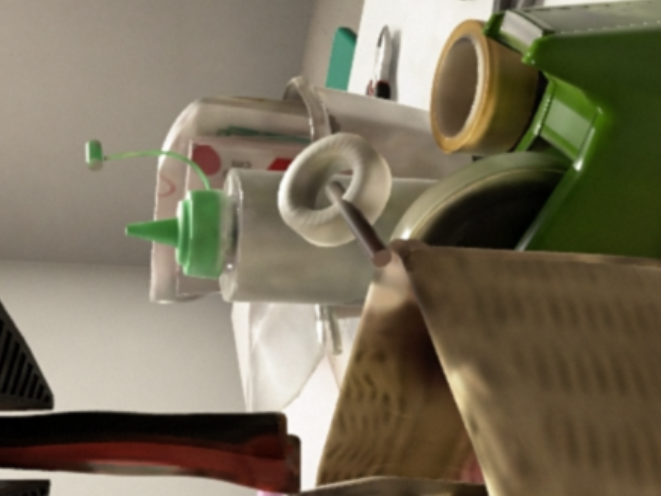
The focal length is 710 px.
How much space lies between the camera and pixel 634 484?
14.2cm

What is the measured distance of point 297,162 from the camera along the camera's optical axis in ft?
0.792

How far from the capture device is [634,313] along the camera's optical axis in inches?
7.72

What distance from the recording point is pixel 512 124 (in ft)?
1.146

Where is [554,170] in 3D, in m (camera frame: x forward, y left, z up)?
(0.293, -0.087, 0.030)

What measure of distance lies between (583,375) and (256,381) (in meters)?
0.304

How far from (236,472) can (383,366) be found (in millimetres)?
68

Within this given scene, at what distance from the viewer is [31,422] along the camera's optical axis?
183 mm

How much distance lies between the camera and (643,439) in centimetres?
15.4

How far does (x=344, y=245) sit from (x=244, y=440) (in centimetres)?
16.9

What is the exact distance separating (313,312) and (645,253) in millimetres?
174

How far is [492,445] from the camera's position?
14.1 cm

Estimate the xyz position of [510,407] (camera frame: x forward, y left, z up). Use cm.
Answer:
(15.3, -3.8, -3.4)

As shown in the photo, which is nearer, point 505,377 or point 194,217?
point 505,377

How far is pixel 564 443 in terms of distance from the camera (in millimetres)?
148

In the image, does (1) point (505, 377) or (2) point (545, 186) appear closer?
(1) point (505, 377)

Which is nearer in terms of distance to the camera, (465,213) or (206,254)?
(465,213)

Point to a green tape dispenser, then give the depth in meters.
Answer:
(655, 165), 0.277 meters
